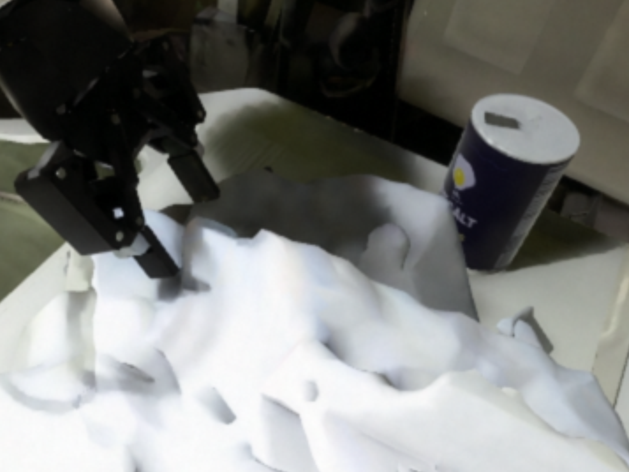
(1) Range to the dark blue salt canister seen at (504, 208) in centimetres?
Solution: 56.3 cm
(2) Point (76, 177) or point (532, 43): which one is nearer the camera?
Solution: Point (76, 177)
(3) How far away does point (184, 361) sit from the point where this was shot in centimetres?
Solution: 38.2 cm
(4) So how far away from us is point (450, 76) in this picture in centimetres?
Solution: 194.1 cm
